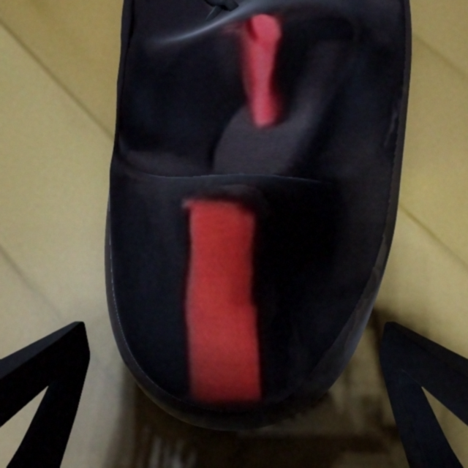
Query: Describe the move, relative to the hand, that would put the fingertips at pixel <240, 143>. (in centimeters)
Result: I'd say 0.2 cm right, 5.1 cm up and 3.7 cm forward.
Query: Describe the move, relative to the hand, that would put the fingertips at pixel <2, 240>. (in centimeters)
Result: I'd say 9.2 cm left, 1.0 cm up and 4.7 cm forward.
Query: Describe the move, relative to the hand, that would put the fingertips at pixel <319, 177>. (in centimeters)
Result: I'd say 2.6 cm right, 4.5 cm up and 2.0 cm forward.
